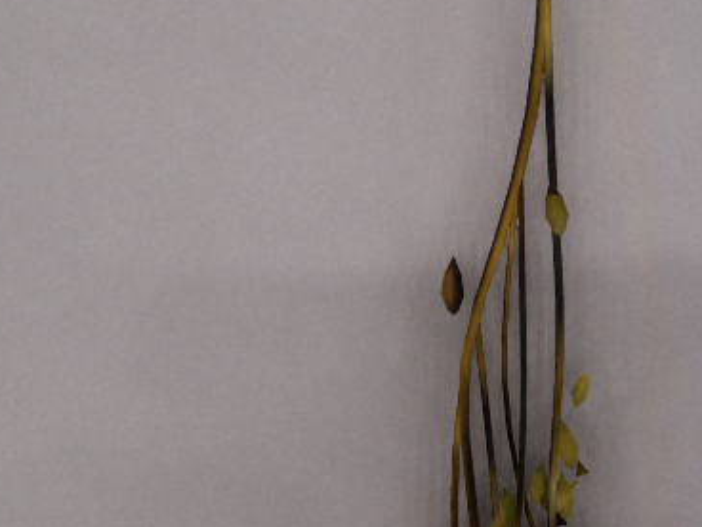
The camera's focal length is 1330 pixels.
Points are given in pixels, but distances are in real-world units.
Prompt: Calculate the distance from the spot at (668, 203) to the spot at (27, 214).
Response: Estimated: 63 mm.

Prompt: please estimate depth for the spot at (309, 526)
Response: I'd estimate 142 mm.

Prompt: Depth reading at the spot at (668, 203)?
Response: It's roughly 129 mm from the lens.

